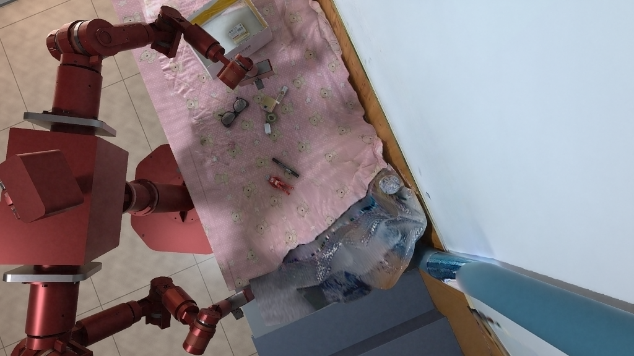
What's the spatial distance between point [148, 194] and the black glasses near [230, 120], in metres? Number only. 0.442
Find the depth of the black glasses near [230, 120]. I need it in metres. Number only. 1.477
Depth estimate for point [30, 212], please. I need it in metres. Number only. 0.575
which is nearer, point [87, 131] or point [195, 234] point [87, 131]
Find the distance between point [127, 23] and point [213, 177]. I need it in metres. Number only. 0.665
